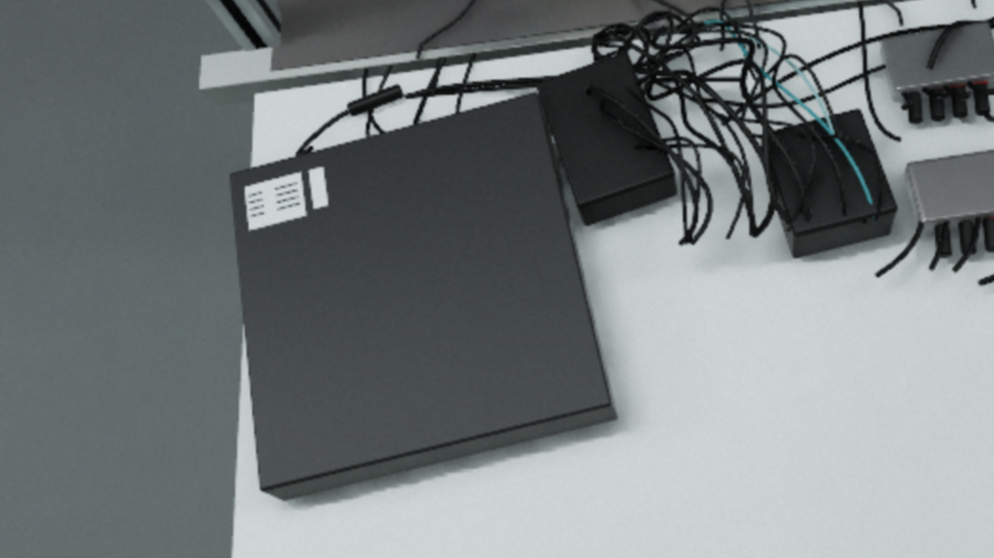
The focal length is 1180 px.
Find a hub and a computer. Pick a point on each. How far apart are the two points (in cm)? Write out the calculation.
Hub: pixel (962, 55), depth ≈ 105.8 cm
Computer: pixel (397, 348), depth ≈ 100.5 cm
Gap in the image plane ≈ 56.2 cm
Depth gap = 105.8 − 100.5 = 5.3 cm
Total distance = √(gap in the image plane² + depth gap²) = √(56.2² + 5.3²) = 56.4 cm
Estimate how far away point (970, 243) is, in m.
0.99
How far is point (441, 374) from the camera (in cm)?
98.8
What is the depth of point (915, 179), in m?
1.02
